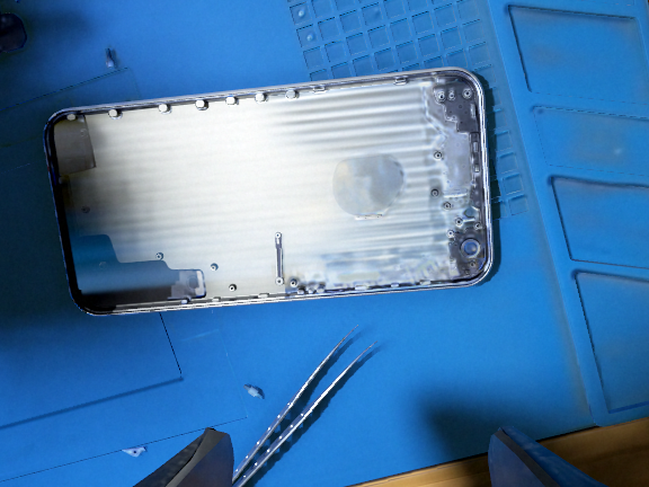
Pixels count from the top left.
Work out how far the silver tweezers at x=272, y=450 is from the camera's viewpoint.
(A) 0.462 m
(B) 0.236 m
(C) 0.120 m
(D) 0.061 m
B
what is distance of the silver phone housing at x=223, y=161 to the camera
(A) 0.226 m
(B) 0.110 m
A
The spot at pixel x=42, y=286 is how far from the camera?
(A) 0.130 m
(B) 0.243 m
B
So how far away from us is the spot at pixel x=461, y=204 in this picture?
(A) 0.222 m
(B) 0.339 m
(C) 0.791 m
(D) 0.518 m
A
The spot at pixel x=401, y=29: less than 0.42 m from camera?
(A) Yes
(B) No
A
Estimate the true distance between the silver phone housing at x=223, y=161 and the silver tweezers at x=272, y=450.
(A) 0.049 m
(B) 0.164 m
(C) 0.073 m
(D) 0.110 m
D
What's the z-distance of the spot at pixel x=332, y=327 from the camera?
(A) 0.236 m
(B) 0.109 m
A
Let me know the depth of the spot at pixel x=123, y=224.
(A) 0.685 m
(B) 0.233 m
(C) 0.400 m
B
